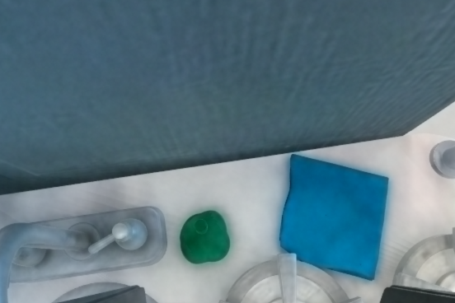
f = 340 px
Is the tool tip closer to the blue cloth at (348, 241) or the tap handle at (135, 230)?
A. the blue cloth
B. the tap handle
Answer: B
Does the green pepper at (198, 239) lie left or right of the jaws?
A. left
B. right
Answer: A
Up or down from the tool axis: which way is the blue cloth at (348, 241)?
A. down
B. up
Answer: A
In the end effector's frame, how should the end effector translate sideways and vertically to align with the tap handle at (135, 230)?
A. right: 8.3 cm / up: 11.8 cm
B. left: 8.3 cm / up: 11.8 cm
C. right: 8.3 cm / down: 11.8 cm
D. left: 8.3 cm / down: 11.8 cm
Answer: D
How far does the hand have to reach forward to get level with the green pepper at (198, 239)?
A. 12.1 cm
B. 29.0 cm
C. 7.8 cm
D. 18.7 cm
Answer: D
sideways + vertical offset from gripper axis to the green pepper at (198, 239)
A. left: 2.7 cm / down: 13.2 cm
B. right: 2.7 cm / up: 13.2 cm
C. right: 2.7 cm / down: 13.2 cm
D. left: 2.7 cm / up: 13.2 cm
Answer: A
